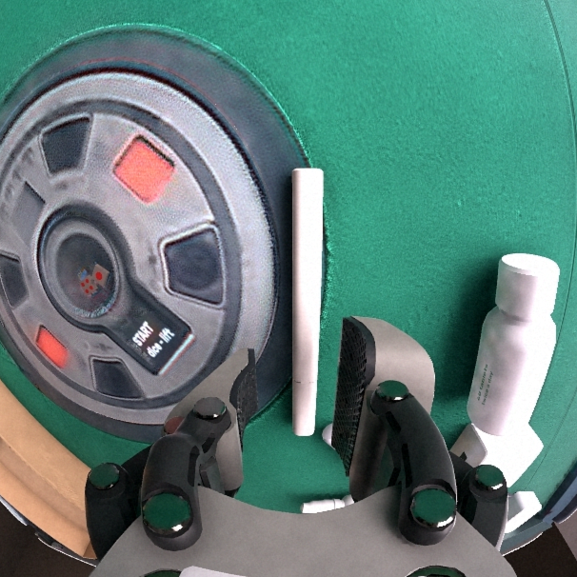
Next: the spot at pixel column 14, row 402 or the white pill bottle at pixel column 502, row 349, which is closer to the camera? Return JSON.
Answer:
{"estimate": "white pill bottle at pixel column 502, row 349"}
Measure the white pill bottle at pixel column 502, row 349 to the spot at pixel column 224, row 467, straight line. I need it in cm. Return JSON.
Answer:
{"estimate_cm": 11.9}
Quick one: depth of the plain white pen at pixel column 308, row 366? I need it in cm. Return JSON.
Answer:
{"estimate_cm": 13.2}
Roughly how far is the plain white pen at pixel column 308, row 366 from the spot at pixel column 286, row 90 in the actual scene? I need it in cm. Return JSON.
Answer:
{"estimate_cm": 11.6}
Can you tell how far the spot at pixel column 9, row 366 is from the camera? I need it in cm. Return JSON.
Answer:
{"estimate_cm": 16.0}
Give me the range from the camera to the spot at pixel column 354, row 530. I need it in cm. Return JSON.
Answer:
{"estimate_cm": 3.9}
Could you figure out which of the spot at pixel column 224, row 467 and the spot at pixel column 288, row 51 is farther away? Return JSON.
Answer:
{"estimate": "spot at pixel column 288, row 51"}
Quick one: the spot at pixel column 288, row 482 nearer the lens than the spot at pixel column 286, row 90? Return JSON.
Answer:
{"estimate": false}
